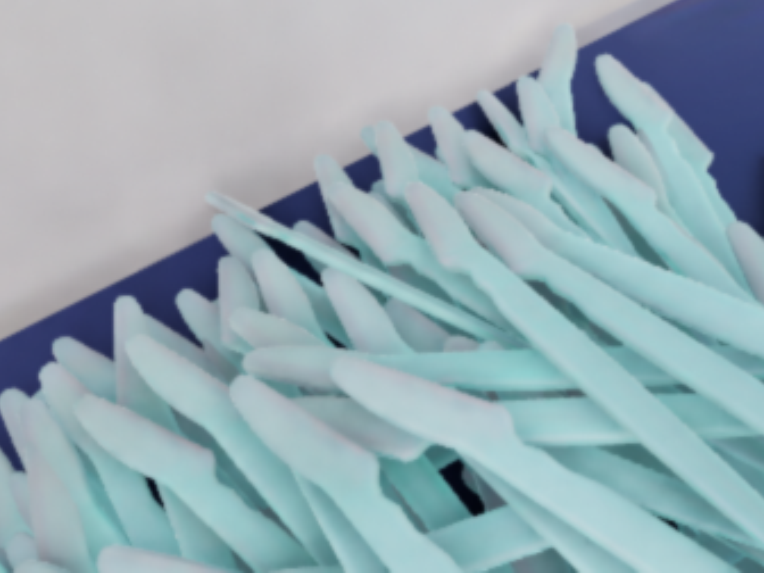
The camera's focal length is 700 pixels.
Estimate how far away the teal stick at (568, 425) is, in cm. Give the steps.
Real size ≈ 1.0 cm
Edge pixels: (568, 398), (568, 445)
Apparent size = 445 - 398 = 47 px
Depth = focal length * real size / apparent size = 700 * 1.0 / 47 = 14.9 cm
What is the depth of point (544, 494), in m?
0.142
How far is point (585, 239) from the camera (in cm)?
19.1
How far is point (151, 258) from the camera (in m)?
0.290
